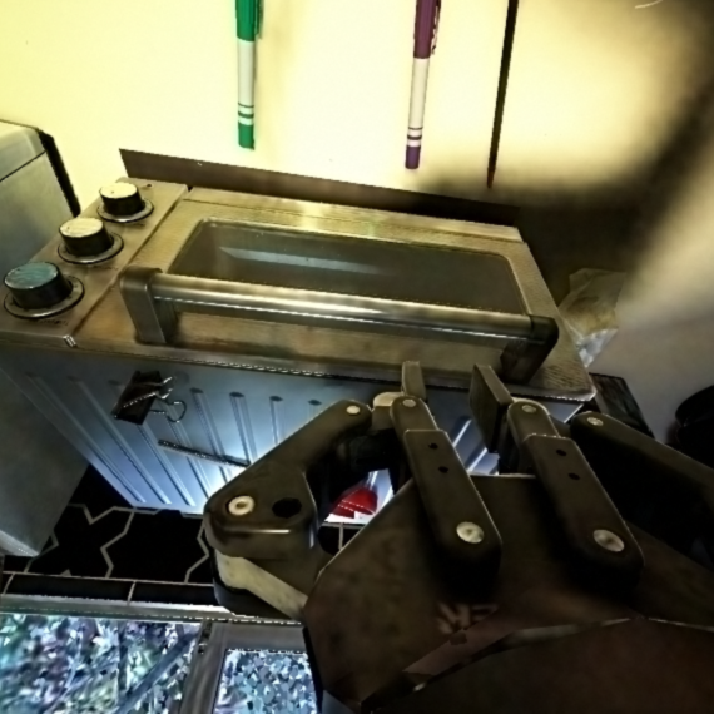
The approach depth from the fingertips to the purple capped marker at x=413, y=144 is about 26.0 cm.
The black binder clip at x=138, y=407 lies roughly 18.9 cm from the fingertips.
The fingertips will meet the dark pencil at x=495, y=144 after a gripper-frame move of 8.4 cm to the right, 13.1 cm up and 26.7 cm forward.
